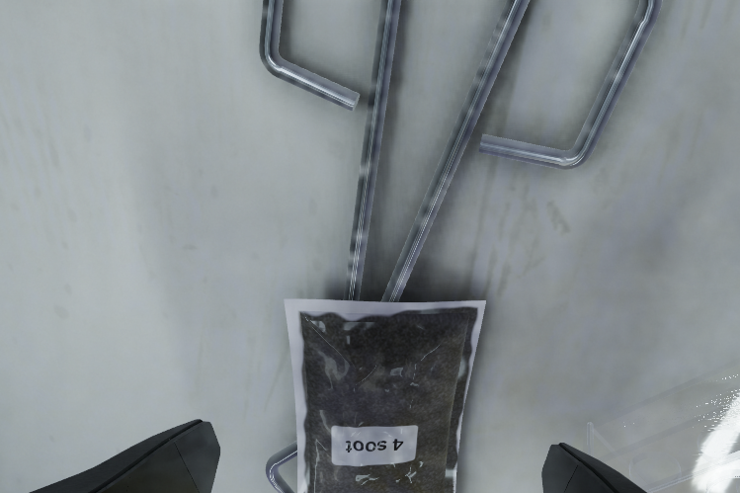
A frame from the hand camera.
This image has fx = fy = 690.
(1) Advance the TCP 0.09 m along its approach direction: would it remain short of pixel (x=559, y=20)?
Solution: nope
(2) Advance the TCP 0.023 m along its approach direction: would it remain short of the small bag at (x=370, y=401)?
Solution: yep
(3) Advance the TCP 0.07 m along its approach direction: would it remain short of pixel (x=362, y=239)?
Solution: nope
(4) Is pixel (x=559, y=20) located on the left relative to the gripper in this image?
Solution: nope
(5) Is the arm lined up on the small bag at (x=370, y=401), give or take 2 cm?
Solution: nope
